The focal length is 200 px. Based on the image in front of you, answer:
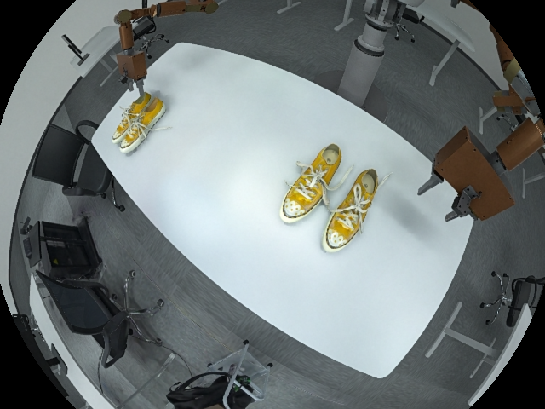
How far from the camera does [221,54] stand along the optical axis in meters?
0.663

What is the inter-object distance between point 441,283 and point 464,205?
1.399ft

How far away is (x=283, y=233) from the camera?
1.674 ft

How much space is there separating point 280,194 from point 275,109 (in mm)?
286

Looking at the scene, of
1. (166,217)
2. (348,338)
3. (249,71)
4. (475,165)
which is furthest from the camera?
(249,71)

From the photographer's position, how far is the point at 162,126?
609 millimetres

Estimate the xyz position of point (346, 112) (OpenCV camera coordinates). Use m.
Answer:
(0.243, -0.302, 0.565)

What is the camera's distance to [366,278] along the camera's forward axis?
18.51 inches

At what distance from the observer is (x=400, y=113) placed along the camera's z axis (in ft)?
4.520

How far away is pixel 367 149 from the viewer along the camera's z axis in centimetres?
53.7

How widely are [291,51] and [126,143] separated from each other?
1.857 meters

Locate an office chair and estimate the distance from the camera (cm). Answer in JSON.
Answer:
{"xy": [94, 305], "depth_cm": 70.2}

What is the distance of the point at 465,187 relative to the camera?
0.205 meters

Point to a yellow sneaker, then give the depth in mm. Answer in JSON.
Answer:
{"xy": [157, 105], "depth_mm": 571}

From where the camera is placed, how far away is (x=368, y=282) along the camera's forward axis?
0.468 meters

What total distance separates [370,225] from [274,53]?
6.462 ft

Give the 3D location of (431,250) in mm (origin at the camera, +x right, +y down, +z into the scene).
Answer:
(503, 147, 463)

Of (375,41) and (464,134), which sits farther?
(375,41)

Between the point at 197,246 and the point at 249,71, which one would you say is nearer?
the point at 197,246
